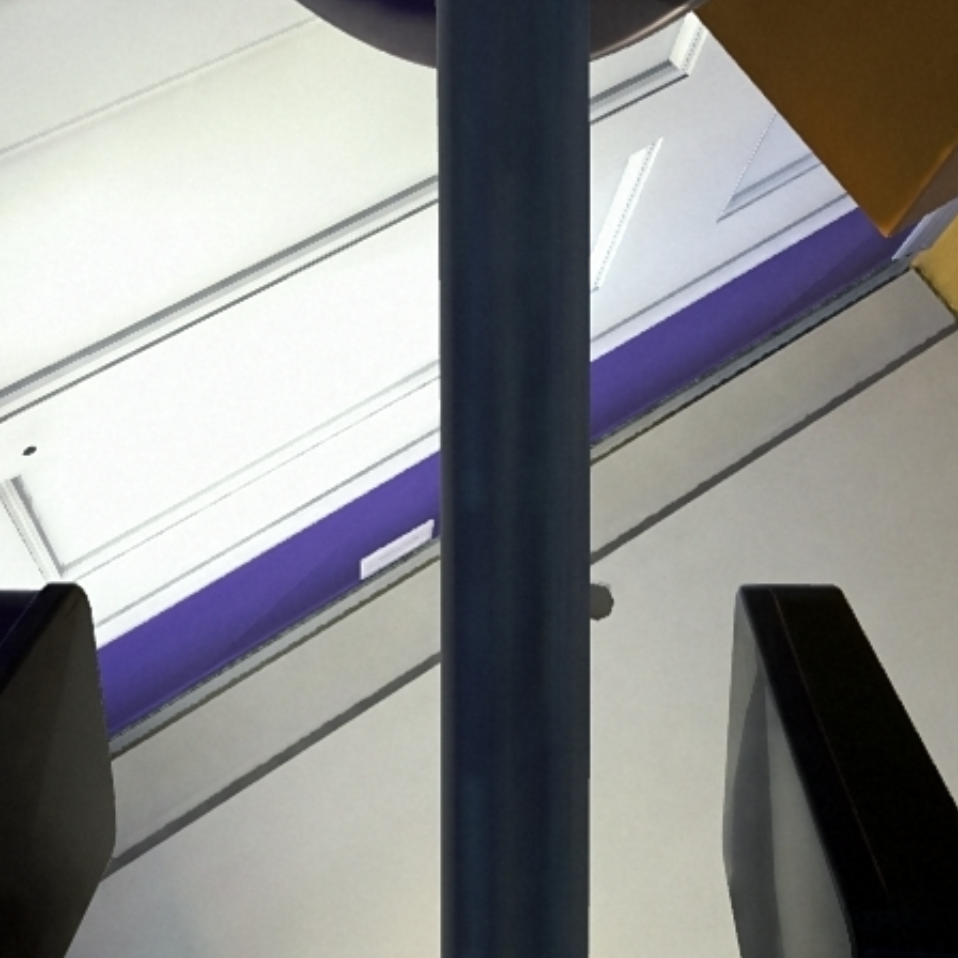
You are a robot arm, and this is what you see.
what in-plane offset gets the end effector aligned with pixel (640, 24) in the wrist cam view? 1.6 centimeters right / 4.5 centimeters up
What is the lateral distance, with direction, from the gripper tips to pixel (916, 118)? 6.3 centimeters right
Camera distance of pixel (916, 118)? 18.5 centimeters
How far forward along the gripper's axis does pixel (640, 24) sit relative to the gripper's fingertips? 1.8 centimeters
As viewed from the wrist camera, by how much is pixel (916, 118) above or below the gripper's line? 3.1 centimeters up
